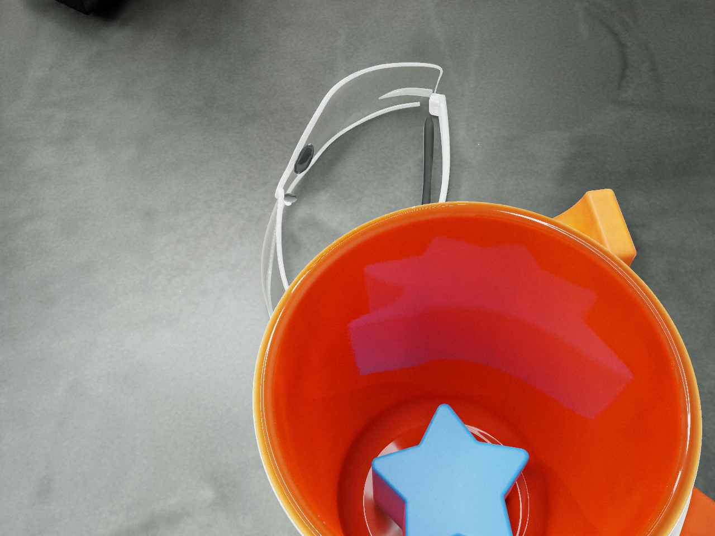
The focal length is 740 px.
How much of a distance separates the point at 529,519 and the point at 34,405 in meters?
0.177

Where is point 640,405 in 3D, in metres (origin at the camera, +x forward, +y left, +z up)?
(0.164, -0.062, -0.030)

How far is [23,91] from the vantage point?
0.348 metres

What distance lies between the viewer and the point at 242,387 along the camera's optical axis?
0.270 meters

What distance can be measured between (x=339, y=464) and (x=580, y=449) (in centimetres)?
7.5

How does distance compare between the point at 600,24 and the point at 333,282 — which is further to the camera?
the point at 600,24

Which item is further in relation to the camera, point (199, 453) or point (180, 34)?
point (180, 34)

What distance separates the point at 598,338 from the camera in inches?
6.98

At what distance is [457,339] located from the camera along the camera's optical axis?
0.216 meters

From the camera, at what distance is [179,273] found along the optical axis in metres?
0.295

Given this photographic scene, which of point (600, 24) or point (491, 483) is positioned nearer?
point (491, 483)

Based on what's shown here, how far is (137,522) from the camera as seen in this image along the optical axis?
247mm

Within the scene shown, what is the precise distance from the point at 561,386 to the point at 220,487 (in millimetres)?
121

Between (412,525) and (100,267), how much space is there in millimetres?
168

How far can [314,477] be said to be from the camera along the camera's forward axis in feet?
0.588

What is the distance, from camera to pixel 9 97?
0.346 metres

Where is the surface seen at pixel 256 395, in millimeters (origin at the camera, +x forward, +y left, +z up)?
(151, 20, -26)
